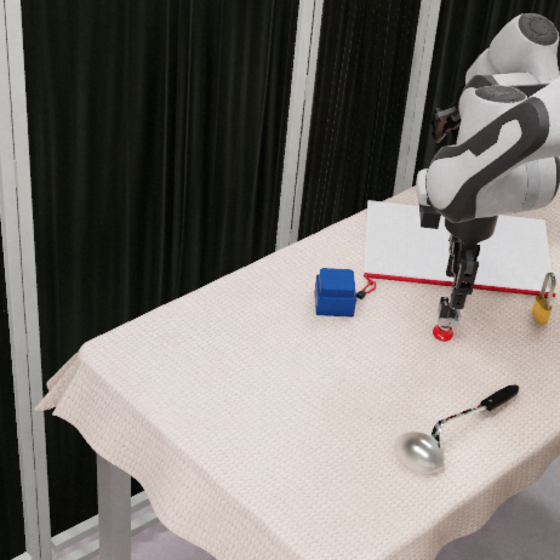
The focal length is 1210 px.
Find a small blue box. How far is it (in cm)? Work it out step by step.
Position in the image: (330, 285)
Opposite edges: (335, 268), (335, 316)
Apparent size = 316 - 268 = 48 px
Actual size ≈ 7.7 cm
Depth = focal length · actual size / apparent size = 1210 · 7.7 / 48 = 194.1 cm
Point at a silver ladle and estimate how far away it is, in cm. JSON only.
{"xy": [423, 452], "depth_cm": 167.6}
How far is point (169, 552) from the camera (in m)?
2.47
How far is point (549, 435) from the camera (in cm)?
177.7
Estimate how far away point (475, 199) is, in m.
1.54
